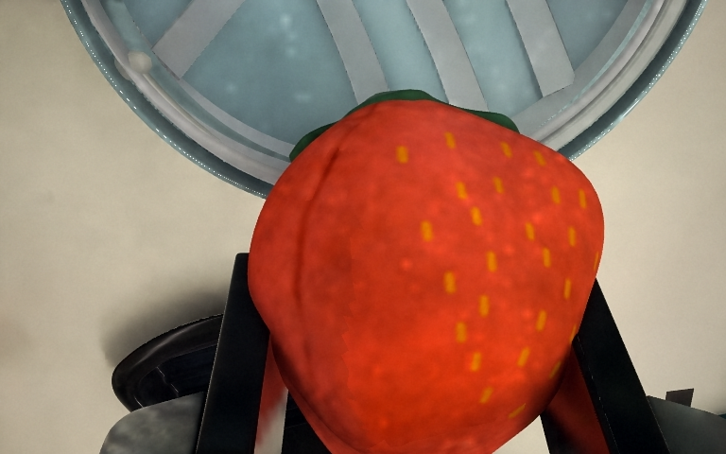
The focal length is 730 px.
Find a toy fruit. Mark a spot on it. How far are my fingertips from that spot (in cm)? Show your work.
Where the fingertips would meet: pixel (411, 299), depth ≈ 11.8 cm
Toy fruit: pixel (445, 303), depth ≈ 8.6 cm
Forward = object depth − fingertip depth = 8.6 − 11.8 = -3.2 cm
Right of the fingertips ≈ 0.2 cm
Down from the fingertips ≈ -0.3 cm
Straight-line distance = √(forward² + right² + down²) = √((-3.2)² + 0.2² + (-0.3)²) = 3.2 cm
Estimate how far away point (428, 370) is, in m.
0.087
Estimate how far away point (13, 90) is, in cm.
34.8
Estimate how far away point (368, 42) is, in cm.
16.4
